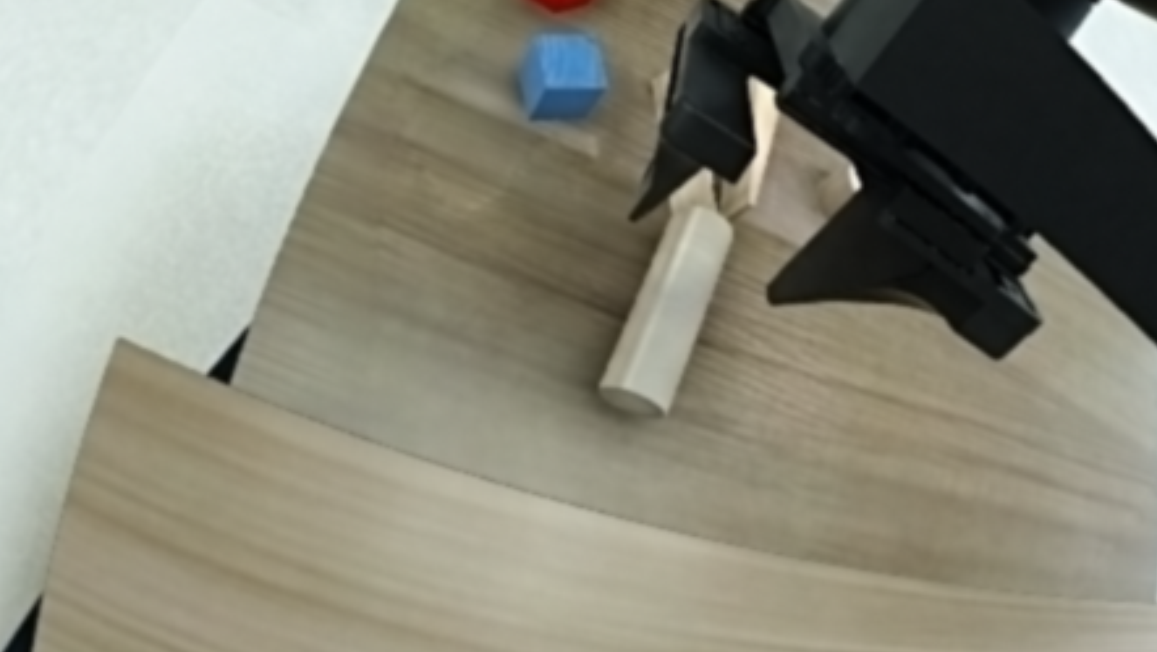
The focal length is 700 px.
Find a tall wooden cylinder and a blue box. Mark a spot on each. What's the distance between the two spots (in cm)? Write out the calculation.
Tall wooden cylinder: pixel (692, 239), depth ≈ 29.6 cm
Blue box: pixel (551, 61), depth ≈ 29.7 cm
Difference in the image plane ≈ 9.8 cm
Depth difference = 29.7 - 29.6 = 0.1 cm
Straight-line distance = sqrt(difference in the image plane^2 + depth difference^2) = sqrt(9.8^2 + 0.1^2) = 9.8 cm
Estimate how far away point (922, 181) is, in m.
0.15
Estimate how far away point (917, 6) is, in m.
0.08
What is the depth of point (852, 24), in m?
0.10
